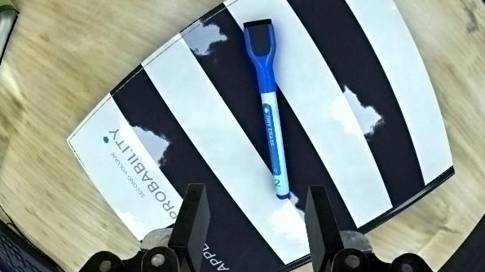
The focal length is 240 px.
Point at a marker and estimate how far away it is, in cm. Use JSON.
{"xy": [266, 98], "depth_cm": 14.6}
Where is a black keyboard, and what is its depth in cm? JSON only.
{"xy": [6, 239], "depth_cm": 22.5}
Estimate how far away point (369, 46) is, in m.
0.142
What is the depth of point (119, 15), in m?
0.157
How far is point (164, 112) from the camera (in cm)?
16.0
